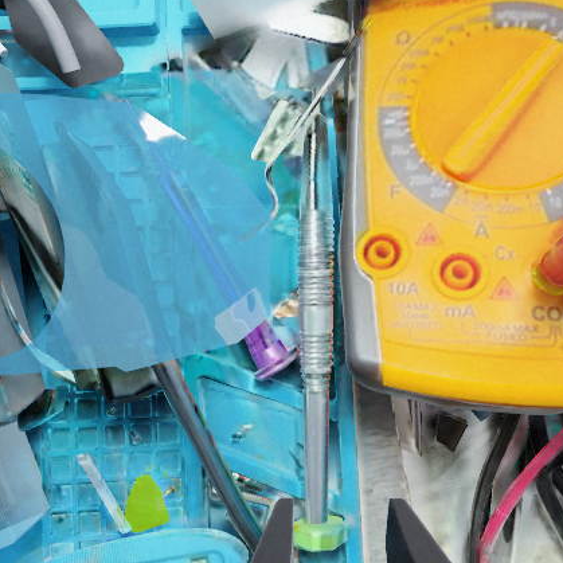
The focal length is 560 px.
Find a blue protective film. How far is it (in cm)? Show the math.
Location: (135, 300)
Endpoints: (68, 96), (77, 369)
Apparent size = sqrt((77 - 68)**2 + (369 - 96)**2) = 273 px
Actual size ~ 6.5 cm
Distance = focal length * actual size / apparent size = 560 * 6.5 / 273 = 13.3 cm
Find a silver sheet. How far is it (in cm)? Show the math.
Location: (262, 11)
Endpoints: (219, 47), (347, 11)
Apparent size = sqrt((347 - 219)**2 + (47 - 11)**2) = 133 px
Actual size ~ 3.9 cm
Distance = focal length * actual size / apparent size = 560 * 3.9 / 133 = 16.4 cm
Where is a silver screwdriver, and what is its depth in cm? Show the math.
Location: (312, 268)
Endpoints: (320, 114), (320, 550)
Apparent size = 550 - 114 = 436 px
Actual size ~ 12.3 cm
Distance = focal length * actual size / apparent size = 560 * 12.3 / 436 = 15.8 cm
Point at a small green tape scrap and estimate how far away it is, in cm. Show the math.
Location: (151, 500)
Endpoints: (135, 480), (151, 527)
Apparent size = sqrt((151 - 135)**2 + (527 - 480)**2) = 50 px
Actual size ~ 1.4 cm
Distance = focal length * actual size / apparent size = 560 * 1.4 / 50 = 15.7 cm
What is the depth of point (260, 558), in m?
0.093
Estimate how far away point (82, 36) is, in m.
0.163
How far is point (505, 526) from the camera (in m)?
0.191
